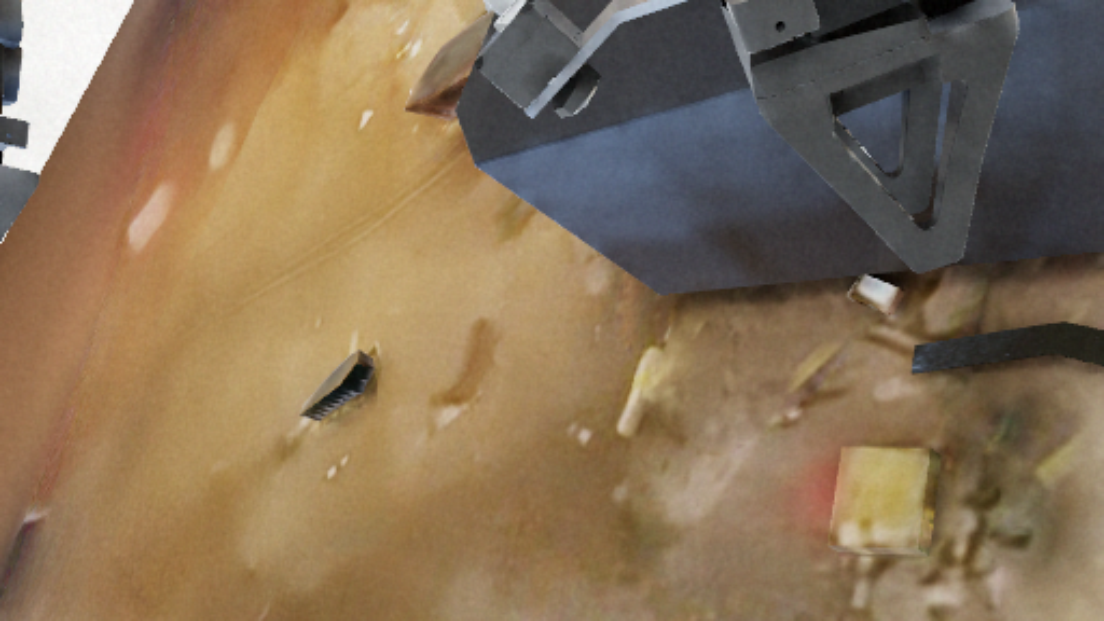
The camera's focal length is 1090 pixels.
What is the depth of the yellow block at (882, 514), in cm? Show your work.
True size ~ 6.7 cm
Edges: (878, 553), (891, 448)
Size in pixels = sqrt((891 - 878)**2 + (553 - 448)**2) = 106 px
Depth = focal length * true size / size in pixels = 1090 * 6.7 / 106 = 68.9 cm
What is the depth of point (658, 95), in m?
0.66
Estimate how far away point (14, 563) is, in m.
1.95
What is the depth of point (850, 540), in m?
0.69
